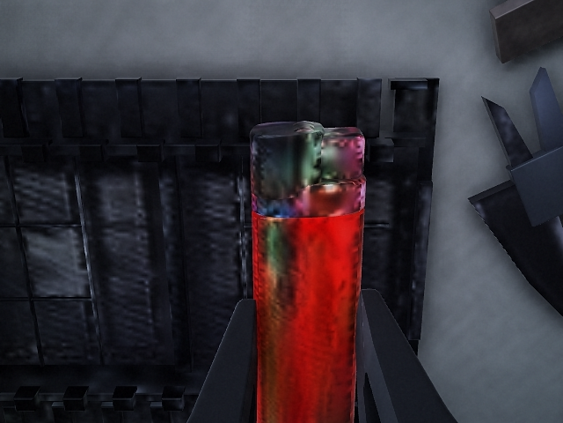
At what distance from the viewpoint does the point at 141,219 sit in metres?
0.14

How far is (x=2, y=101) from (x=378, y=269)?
93 mm

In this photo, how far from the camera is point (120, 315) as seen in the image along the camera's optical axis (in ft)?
0.51

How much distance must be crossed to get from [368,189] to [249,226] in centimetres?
3.0

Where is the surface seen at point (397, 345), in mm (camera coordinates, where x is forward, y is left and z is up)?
(96, -19, -22)

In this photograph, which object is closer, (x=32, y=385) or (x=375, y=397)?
(x=375, y=397)

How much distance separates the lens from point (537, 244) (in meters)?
0.14

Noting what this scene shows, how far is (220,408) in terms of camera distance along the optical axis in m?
0.09

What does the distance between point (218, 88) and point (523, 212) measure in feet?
0.25

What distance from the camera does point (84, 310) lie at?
15.3 centimetres

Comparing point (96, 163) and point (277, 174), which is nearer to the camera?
point (277, 174)

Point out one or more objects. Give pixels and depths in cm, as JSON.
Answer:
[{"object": "black vernier caliper", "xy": [526, 218], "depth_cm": 14.2}]

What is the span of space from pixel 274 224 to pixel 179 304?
0.164ft

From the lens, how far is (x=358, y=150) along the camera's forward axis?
0.350ft

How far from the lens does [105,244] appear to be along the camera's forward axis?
0.15 m

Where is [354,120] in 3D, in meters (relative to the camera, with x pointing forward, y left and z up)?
(0.126, -0.015, 0.019)

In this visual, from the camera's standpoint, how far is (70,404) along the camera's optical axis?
146 mm

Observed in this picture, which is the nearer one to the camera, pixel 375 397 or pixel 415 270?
pixel 375 397
